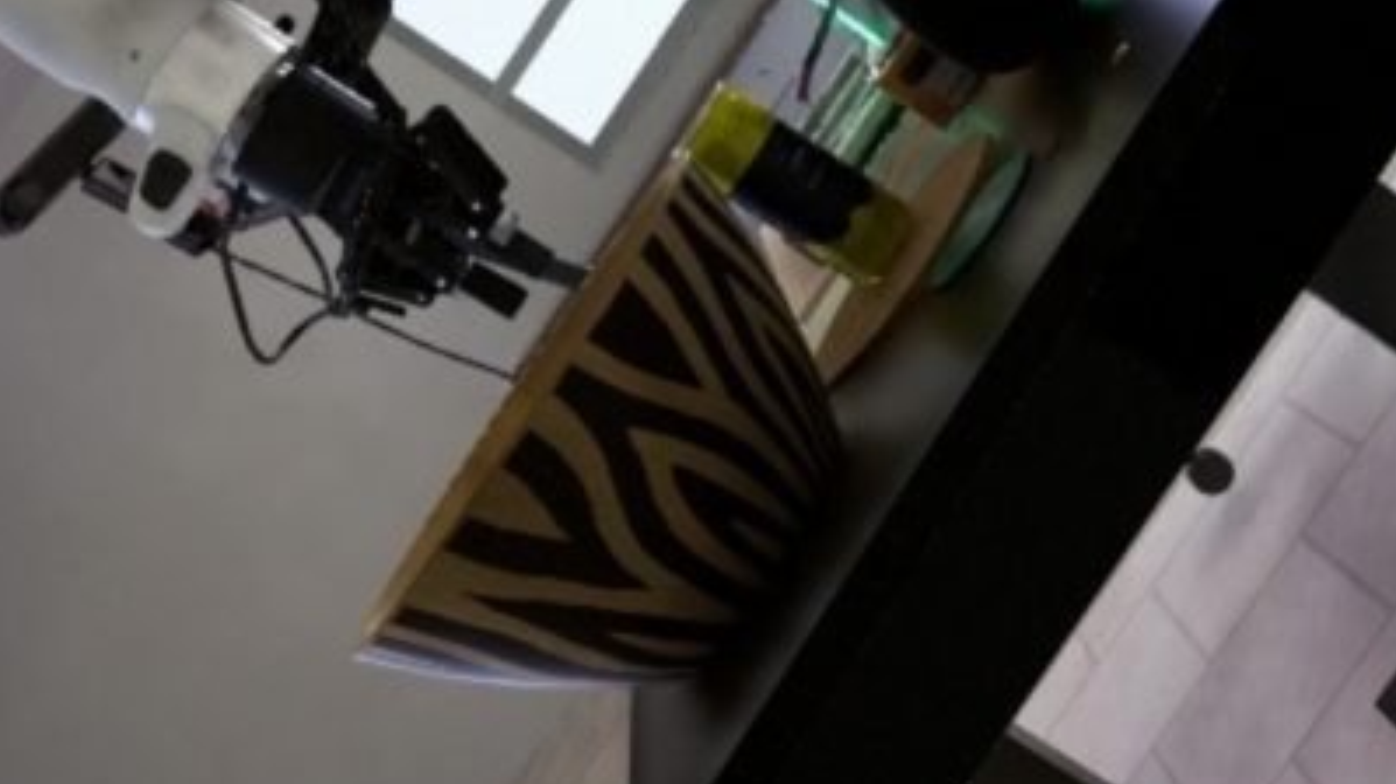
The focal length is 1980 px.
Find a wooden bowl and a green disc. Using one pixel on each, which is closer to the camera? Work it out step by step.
Wooden bowl: at (684, 397), depth ~ 92.1 cm
Green disc: at (1005, 190), depth ~ 101.8 cm
Depths: 92.1 < 101.8
Closer: wooden bowl
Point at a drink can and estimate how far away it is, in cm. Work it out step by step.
Location: (830, 229)
Edges: (692, 117), (898, 255)
Span in pixels = sqrt((898 - 692)**2 + (255 - 117)**2) = 248 px
Actual span ~ 14.4 cm
Depth = focal length * actual span / span in pixels = 1980 * 14.4 / 248 = 115.0 cm
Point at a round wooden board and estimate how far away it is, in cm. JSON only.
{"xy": [834, 351], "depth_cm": 116.6}
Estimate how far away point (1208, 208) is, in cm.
88.8
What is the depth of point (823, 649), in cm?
85.9
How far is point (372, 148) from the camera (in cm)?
107.6
